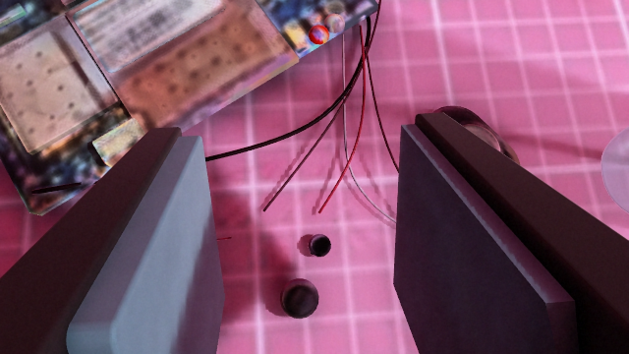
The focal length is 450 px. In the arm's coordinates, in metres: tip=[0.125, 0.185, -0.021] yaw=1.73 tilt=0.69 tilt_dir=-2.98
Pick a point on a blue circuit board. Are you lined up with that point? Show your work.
Blue circuit board: at (49, 125)
Spot straight below the gripper: (302, 241)
Offset right in the picture ≈ -0.053 m
Offset up in the picture ≈ 0.029 m
Picture right, in the arm's axes = (cos(yaw), sin(yaw)) = (cos(1.73), sin(1.73)) = (-0.159, 0.987)
Picture up, in the arm's axes = (-sin(yaw), cos(yaw)) = (-0.987, -0.159)
Move = offset right · picture right + offset up · picture up = -0.053 · (-0.159, 0.987) + 0.029 · (-0.987, -0.159) = (-0.020, -0.057) m
Goal = tip + move = (0.125, 0.185) + (-0.020, -0.057) = (0.105, 0.128) m
Distance to move = √((-0.020)² + (-0.057)²) = 0.060 m
Lined up (within 0.02 m)? 0.060 ≥ 0.02, so no
